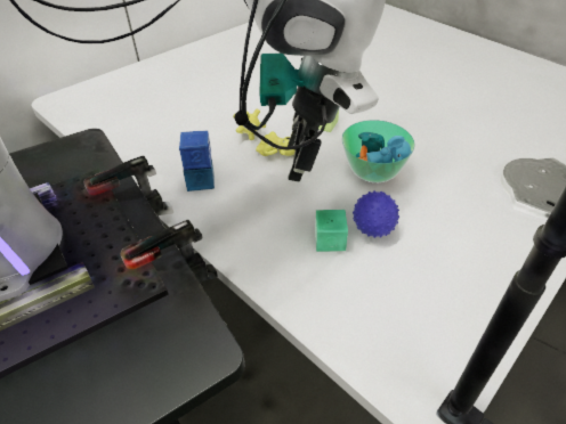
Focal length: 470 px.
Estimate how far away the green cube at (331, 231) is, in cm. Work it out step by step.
Physical span: about 7.4 cm
Endpoints: (331, 210), (331, 251)
Span in the image = 251 - 210 = 41 px
Depth = focal length * physical span / span in the image = 470 * 7.4 / 41 = 84.8 cm
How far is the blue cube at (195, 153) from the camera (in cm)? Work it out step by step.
Physical span: about 7.3 cm
Endpoints: (194, 131), (196, 168)
Span in the image = sqrt((196 - 194)^2 + (168 - 131)^2) = 37 px
Depth = focal length * physical span / span in the image = 470 * 7.3 / 37 = 92.7 cm
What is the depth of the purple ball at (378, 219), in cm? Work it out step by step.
Physical span: about 8.2 cm
Endpoints: (367, 193), (385, 235)
Span in the image = sqrt((385 - 367)^2 + (235 - 193)^2) = 46 px
Depth = focal length * physical span / span in the image = 470 * 8.2 / 46 = 83.8 cm
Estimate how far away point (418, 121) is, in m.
1.168
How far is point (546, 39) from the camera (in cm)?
143.5
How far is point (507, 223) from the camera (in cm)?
90.8
